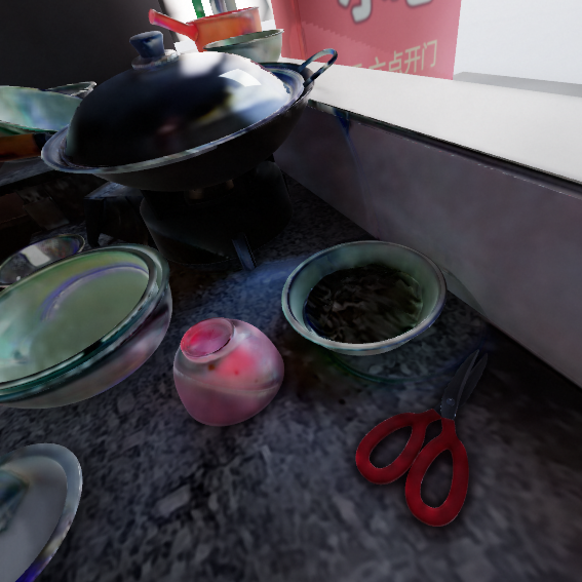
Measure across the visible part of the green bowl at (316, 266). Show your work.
Real size ≈ 18.3 cm
Edges: (283, 311), (446, 284)
Size in the image = √((446 - 283)² + (311 - 284)²) = 165 px
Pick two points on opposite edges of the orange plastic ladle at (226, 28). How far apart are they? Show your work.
Real size ≈ 23.0 cm
Edges: (170, 30), (261, 28)
Size in the image = √((261 - 170)² + (30 - 28)²) = 91 px
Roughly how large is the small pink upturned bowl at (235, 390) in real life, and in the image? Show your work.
Real size ≈ 11.5 cm
Edges: (202, 320), (250, 417)
Size in the image = √((250 - 202)² + (417 - 320)²) = 108 px
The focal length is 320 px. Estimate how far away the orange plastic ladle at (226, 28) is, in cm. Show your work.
Depth = focal length × real size / size in the image = 320 × 23.0 / 91 = 80.9 cm
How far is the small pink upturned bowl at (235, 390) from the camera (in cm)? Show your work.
Depth = focal length × real size / size in the image = 320 × 11.5 / 108 = 34.1 cm
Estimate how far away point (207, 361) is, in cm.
31.2
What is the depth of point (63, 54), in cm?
132.0
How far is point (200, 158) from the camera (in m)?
0.365
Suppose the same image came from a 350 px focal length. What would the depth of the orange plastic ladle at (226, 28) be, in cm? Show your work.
Depth = focal length × real size / size in the image = 350 × 23.0 / 91 = 88.5 cm
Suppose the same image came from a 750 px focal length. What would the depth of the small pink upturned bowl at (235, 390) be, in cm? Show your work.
Depth = focal length × real size / size in the image = 750 × 11.5 / 108 = 79.9 cm
